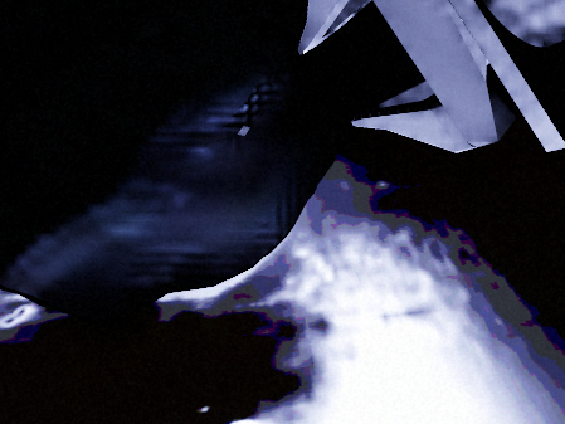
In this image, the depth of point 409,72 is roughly 371 mm.
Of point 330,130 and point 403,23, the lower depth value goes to point 403,23.
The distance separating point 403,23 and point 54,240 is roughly 231 mm.
